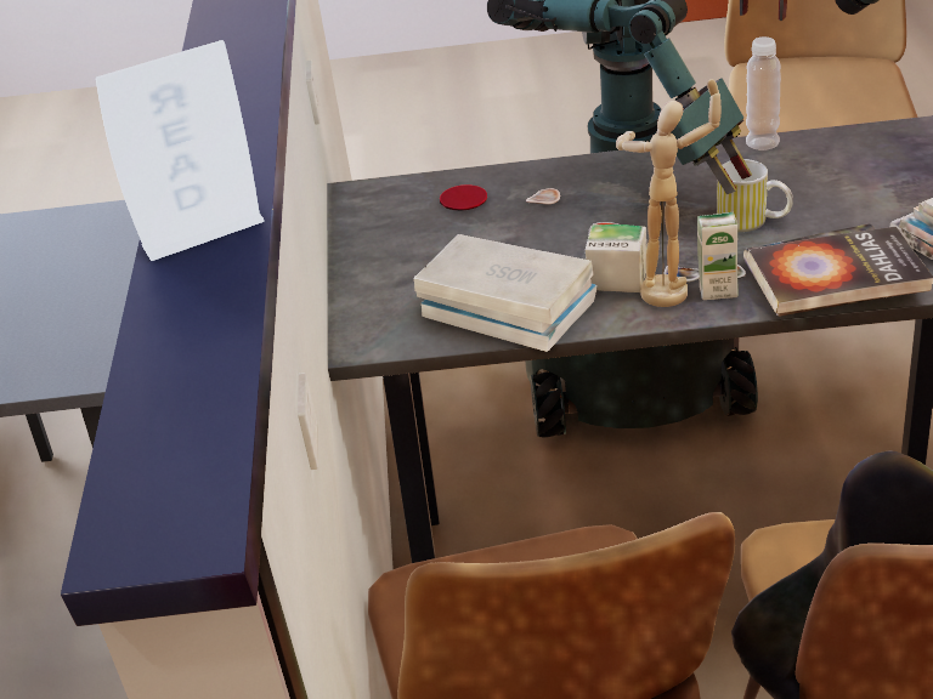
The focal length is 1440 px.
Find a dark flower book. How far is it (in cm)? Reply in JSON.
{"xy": [801, 287], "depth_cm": 212.0}
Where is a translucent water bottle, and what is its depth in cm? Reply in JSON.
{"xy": [765, 109], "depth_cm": 252.2}
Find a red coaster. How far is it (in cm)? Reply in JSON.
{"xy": [465, 193], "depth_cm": 253.3}
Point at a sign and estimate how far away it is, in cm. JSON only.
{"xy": [198, 125], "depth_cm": 157.6}
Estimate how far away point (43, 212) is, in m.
2.627
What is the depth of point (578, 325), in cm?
217.8
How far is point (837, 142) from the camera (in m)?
2.569
